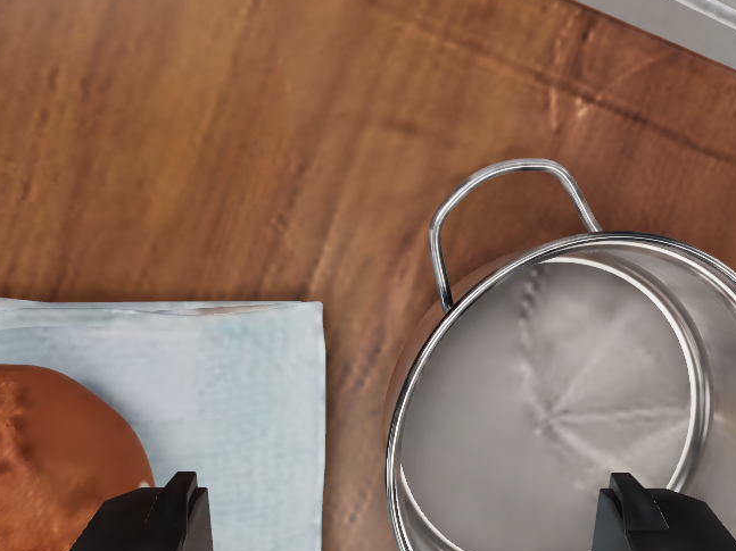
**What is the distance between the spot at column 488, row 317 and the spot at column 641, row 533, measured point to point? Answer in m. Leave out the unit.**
0.115

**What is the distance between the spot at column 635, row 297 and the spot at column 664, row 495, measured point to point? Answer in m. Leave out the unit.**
0.120

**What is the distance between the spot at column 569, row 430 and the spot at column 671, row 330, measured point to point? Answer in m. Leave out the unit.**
0.037

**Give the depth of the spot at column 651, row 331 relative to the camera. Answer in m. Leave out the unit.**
0.226

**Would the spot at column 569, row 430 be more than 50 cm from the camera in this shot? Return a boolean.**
false

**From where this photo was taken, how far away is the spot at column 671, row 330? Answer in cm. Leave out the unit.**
22.8

